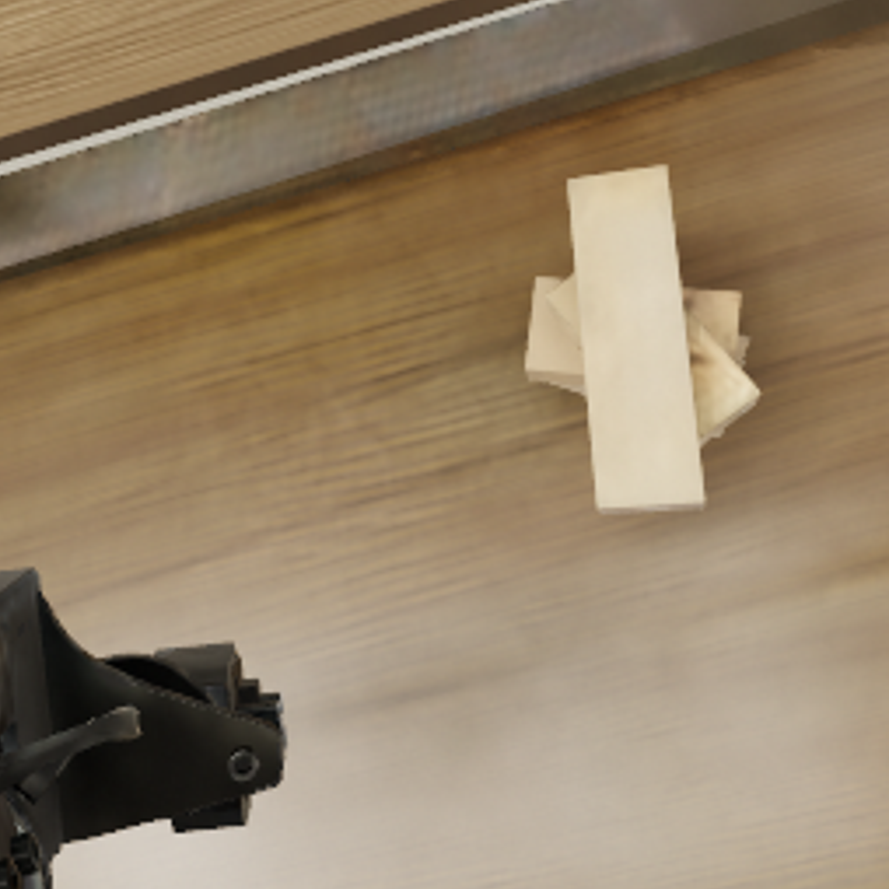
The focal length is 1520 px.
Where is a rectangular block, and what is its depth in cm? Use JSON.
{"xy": [624, 351], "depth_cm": 41.6}
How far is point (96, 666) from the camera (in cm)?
25.2
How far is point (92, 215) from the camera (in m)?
0.560
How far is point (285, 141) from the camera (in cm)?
55.3
